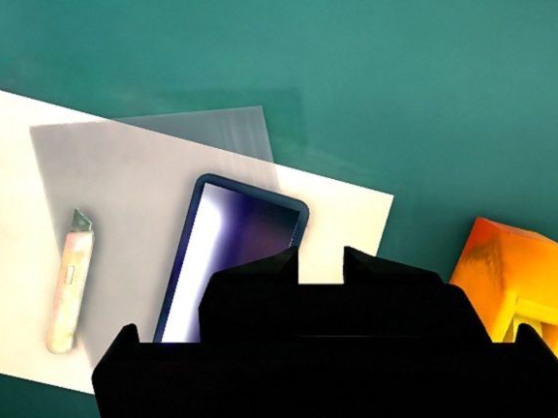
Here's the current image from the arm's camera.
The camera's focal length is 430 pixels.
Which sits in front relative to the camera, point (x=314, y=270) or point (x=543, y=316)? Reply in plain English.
In the depth comparison of point (x=314, y=270) and point (x=543, y=316), the closer one is point (x=543, y=316).

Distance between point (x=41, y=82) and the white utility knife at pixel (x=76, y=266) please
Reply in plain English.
The straight-line distance between point (x=41, y=82) and the white utility knife at pixel (x=76, y=266) is 12.9 cm.

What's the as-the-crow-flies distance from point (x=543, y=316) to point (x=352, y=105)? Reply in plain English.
The distance separating point (x=543, y=316) and point (x=352, y=105) is roughly 17.9 cm.

